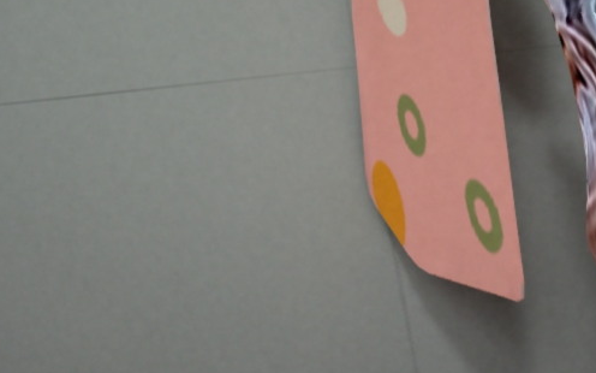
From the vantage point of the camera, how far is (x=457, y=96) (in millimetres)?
1468

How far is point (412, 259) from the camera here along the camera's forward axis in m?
1.545

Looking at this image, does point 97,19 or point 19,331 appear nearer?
point 19,331

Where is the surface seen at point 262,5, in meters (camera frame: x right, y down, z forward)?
(-0.040, -0.203, 1.643)

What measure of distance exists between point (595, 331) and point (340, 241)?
11.72 inches

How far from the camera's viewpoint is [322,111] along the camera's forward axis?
1621 millimetres

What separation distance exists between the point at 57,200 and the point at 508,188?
0.475 m

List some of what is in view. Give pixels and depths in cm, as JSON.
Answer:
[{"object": "pink case", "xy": [428, 137], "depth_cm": 150.4}]

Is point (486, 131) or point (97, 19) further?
point (97, 19)

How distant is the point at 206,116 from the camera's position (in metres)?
1.598

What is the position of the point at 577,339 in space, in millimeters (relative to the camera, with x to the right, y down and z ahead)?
(305, 167, 1600)

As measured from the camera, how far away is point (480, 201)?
4.727ft

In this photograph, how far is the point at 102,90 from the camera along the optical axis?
5.204 feet

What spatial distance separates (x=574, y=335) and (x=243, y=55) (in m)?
0.475

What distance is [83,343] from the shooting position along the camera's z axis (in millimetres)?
1512

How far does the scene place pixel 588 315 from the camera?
1.609 metres

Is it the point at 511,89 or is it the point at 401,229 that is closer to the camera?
the point at 401,229

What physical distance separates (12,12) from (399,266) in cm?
50.1
